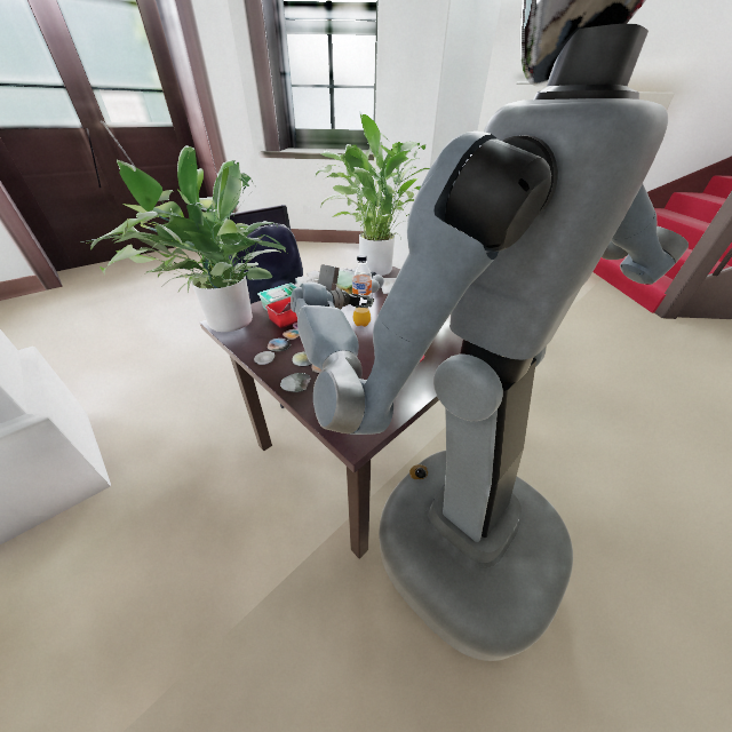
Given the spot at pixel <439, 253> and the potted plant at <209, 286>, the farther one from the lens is the potted plant at <209, 286>.
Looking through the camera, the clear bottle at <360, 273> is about 0.99 m away.
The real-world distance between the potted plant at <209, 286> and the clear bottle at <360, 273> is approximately 0.49 m.
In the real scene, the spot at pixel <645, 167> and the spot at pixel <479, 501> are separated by 0.72 m, point to point.
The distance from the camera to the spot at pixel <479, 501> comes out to 0.80 m.
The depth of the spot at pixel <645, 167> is 0.42 m.
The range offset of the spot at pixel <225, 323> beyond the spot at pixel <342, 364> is 0.52 m.
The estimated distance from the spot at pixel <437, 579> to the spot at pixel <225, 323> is 1.01 m.
